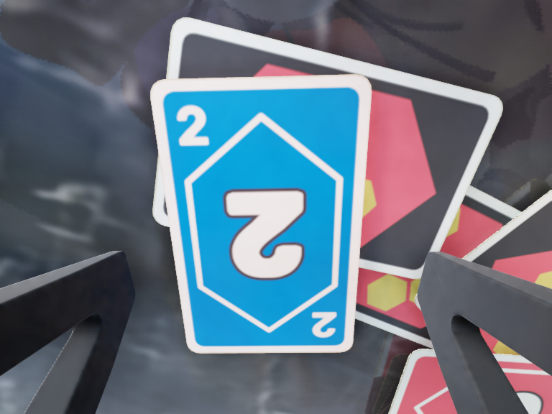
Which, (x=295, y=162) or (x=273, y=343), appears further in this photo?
(x=273, y=343)

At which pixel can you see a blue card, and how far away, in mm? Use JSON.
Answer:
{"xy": [273, 155], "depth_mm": 83}

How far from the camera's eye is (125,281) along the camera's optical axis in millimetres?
74

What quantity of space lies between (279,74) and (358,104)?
21 mm

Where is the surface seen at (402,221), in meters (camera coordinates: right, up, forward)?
(0.037, -0.004, 0.091)

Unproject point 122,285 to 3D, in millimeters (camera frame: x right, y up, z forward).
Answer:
(-36, -18, 72)

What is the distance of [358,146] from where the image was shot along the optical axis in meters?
0.082

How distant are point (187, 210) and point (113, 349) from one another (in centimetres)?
3.8

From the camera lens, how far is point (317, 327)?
0.102 metres

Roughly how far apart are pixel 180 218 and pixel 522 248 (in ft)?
0.346

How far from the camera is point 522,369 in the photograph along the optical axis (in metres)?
0.108

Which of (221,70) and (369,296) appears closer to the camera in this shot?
(221,70)

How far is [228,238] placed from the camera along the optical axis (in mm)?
92

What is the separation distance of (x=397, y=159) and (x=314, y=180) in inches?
0.93

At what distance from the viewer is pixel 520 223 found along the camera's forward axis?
0.094m

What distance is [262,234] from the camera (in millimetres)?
91

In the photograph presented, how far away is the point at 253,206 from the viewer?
0.088 m

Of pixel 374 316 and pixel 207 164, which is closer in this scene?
pixel 207 164
